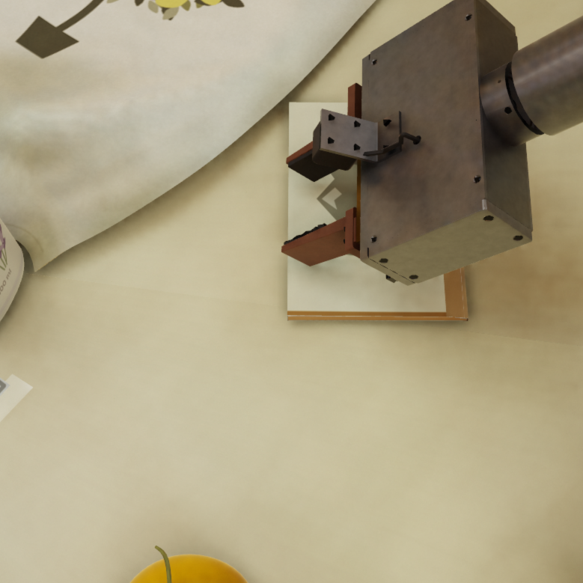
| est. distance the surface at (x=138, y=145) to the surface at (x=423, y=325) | 0.231 meters |
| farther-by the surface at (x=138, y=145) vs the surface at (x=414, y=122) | 0.112 meters |
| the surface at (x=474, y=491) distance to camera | 0.521 meters |
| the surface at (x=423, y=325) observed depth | 0.569 meters |
